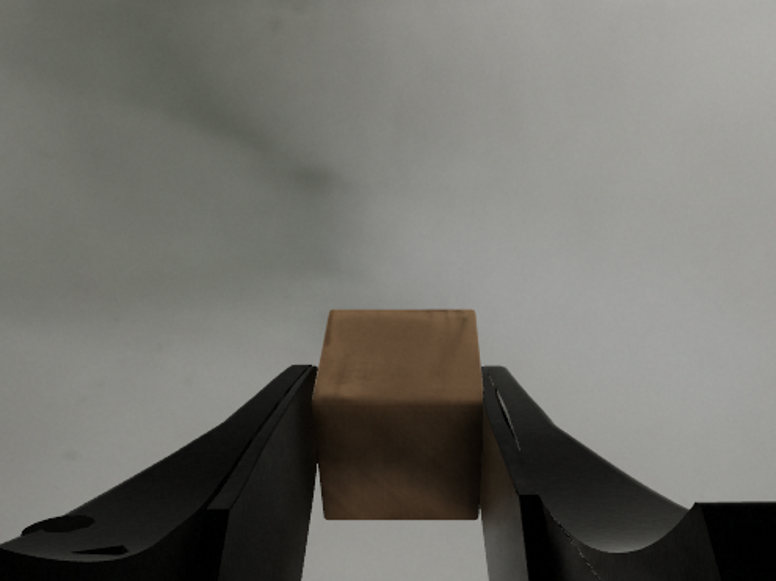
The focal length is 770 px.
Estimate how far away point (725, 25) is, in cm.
18.0
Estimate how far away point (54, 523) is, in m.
0.08
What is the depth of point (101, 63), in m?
0.18
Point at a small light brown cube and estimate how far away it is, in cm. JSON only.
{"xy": [400, 414], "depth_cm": 13.1}
